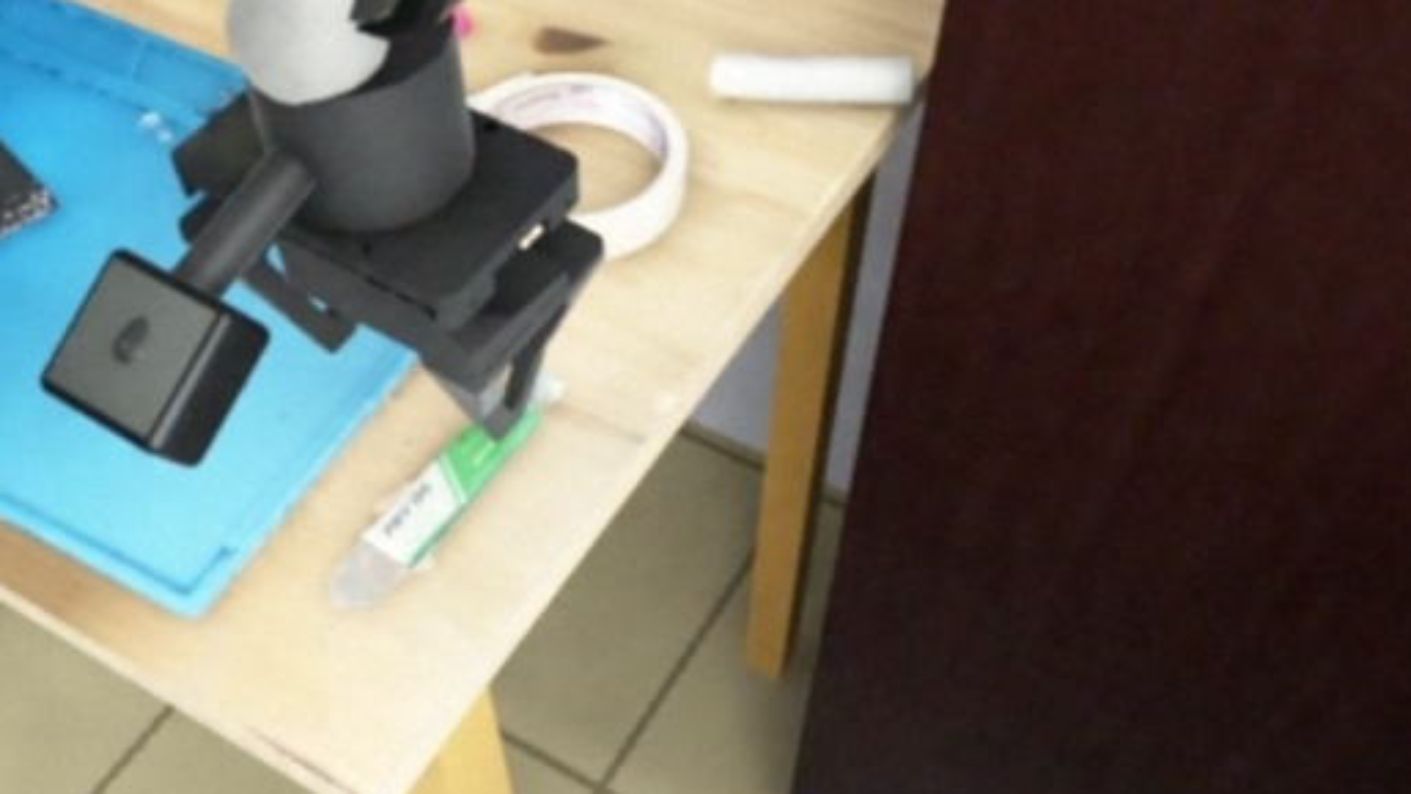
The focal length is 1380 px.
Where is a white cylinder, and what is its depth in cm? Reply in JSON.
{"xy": [857, 75], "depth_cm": 62.7}
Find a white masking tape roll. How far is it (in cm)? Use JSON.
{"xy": [528, 92], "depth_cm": 61.6}
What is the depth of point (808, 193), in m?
0.608
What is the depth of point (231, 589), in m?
0.496
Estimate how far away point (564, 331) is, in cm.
56.4
